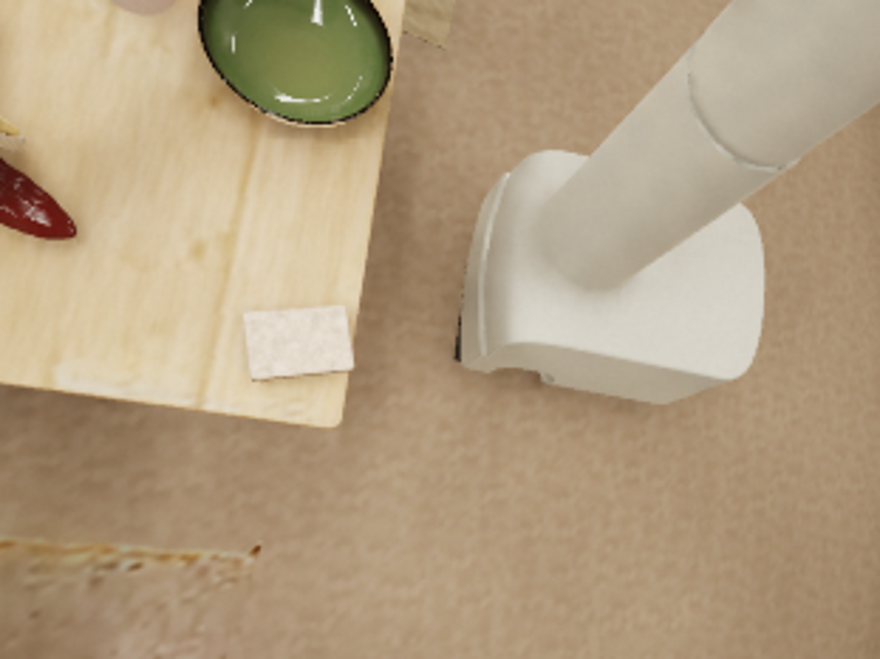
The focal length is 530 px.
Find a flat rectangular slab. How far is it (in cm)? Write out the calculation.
Position in the image: (304, 332)
Edge pixels: (246, 347), (350, 336)
Apparent size = √((350 − 246)² + (347 − 336)²) = 105 px
Physical size ≈ 10.5 cm
Distance = focal length × physical size ÷ apparent size = 530 × 10.5 ÷ 105 = 53.0 cm
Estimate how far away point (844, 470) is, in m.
1.387
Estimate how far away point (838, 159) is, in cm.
154.6
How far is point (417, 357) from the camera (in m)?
1.060
